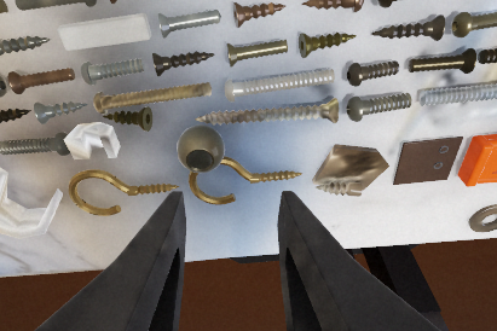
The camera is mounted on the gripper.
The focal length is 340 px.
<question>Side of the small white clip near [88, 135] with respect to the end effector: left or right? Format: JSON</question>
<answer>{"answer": "left"}</answer>
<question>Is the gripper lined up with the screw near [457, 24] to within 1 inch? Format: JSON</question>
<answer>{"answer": false}</answer>
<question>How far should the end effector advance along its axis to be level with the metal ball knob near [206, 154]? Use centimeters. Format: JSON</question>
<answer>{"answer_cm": 3.7}</answer>
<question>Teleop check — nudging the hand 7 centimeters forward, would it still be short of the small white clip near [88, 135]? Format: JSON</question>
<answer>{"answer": false}</answer>
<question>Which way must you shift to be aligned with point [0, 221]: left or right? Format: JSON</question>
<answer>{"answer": "left"}</answer>
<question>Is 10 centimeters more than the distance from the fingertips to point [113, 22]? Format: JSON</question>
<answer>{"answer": true}</answer>
